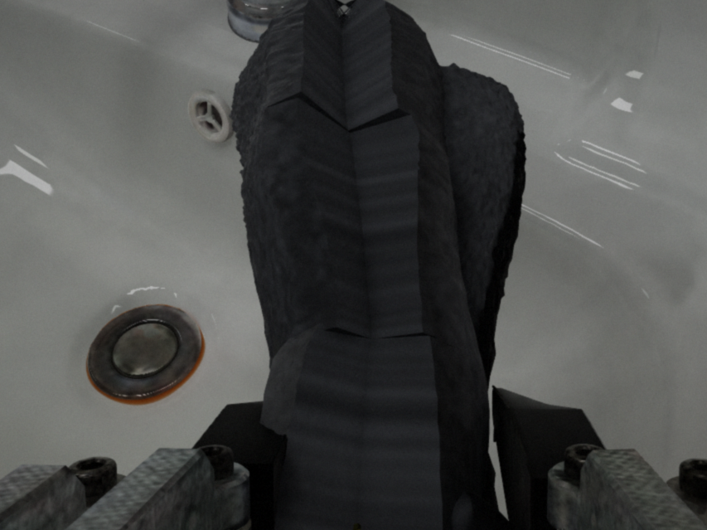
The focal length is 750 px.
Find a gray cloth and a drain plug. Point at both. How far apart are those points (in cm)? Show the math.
Gray cloth: pixel (336, 132), depth ≈ 15.4 cm
Drain plug: pixel (156, 350), depth ≈ 41.8 cm
Offset in the image plane ≈ 14.8 cm
Depth offset = 41.8 - 15.4 = 26.4 cm
Straight-line distance = sqrt(offset in the image plane^2 + depth offset^2) = sqrt(14.8^2 + 26.4^2) = 30.3 cm
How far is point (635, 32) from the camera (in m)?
0.332
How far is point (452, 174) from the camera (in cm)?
17.3
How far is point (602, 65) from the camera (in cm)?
35.0
